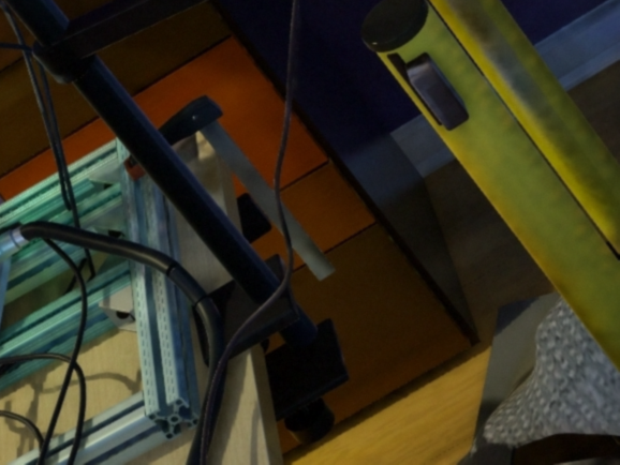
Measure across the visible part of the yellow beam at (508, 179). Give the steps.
Physical span ≈ 6.1 cm
Opposite edges: (487, 196), (540, 155)
Span in pixels = sqrt((540 - 487)^2 + (196 - 155)^2) = 67 px
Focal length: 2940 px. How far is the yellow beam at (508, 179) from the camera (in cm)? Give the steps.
Depth = focal length * physical span / span in pixels = 2940 * 6.1 / 67 = 267.7 cm
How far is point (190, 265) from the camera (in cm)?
279.8
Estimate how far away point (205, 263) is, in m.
2.79
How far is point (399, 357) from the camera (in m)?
3.81
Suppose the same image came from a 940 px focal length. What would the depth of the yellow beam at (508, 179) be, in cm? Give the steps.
Depth = focal length * physical span / span in pixels = 940 * 6.1 / 67 = 85.6 cm
